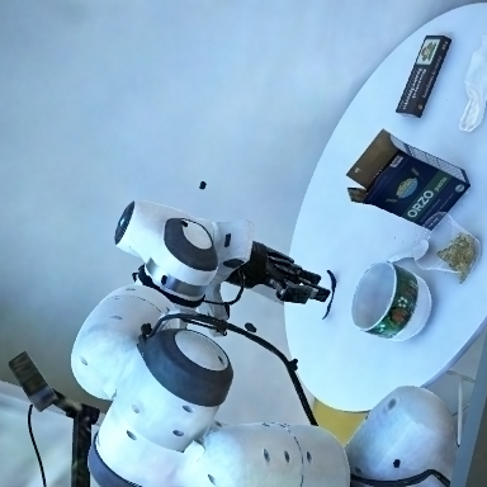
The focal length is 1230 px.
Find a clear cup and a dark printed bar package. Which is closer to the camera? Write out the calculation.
Clear cup: at (467, 250), depth ≈ 190.4 cm
Dark printed bar package: at (415, 108), depth ≈ 222.0 cm
Depths: 190.4 < 222.0
Closer to the camera: clear cup
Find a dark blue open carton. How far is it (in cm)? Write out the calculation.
Pixel: (416, 185)
Opposite edges: (358, 159), (451, 208)
Span in the image = √((451 − 358)² + (208 − 159)²) = 105 px
Physical span ≈ 17.5 cm
Distance from the camera = focal length × physical span ÷ span in the image = 1230 × 17.5 ÷ 105 = 205.0 cm
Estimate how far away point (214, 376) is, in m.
1.353
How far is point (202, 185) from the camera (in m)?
1.720
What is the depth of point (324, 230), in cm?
239.3
